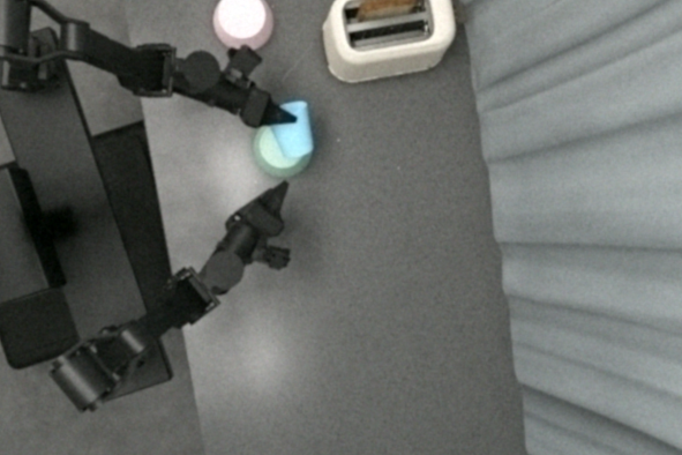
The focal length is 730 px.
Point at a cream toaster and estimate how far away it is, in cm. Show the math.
Location: (435, 9)
Edges: (322, 42), (465, 18)
Size in pixels = √((465 − 322)² + (42 − 18)²) = 145 px
Real size ≈ 27.3 cm
Distance from the camera = focal length × real size ÷ size in pixels = 730 × 27.3 ÷ 145 = 137.4 cm
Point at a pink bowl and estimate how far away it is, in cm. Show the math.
Location: (252, 12)
Edges: (213, 17), (273, 22)
Size in pixels = √((273 − 213)² + (22 − 17)²) = 60 px
Real size ≈ 11.3 cm
Distance from the camera = focal length × real size ÷ size in pixels = 730 × 11.3 ÷ 60 = 137.5 cm
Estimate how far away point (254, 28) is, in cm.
137.4
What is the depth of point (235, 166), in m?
1.43
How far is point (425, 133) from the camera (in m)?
1.46
